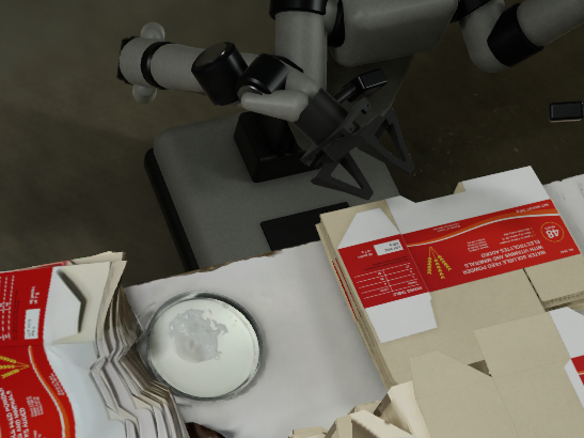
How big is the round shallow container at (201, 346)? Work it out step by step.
Real size ≈ 14.8 cm
Edge pixels: (145, 346), (262, 346)
Size in the image = 262 − 145 = 117 px
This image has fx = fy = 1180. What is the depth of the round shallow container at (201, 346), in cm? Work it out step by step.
Depth = focal length × real size ÷ size in the image = 1180 × 14.8 ÷ 117 = 149.3 cm
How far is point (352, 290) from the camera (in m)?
1.518
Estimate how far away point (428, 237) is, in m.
1.574
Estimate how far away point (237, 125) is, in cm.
246.8
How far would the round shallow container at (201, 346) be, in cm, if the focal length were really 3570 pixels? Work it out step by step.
Depth = focal length × real size ÷ size in the image = 3570 × 14.8 ÷ 117 = 451.6 cm
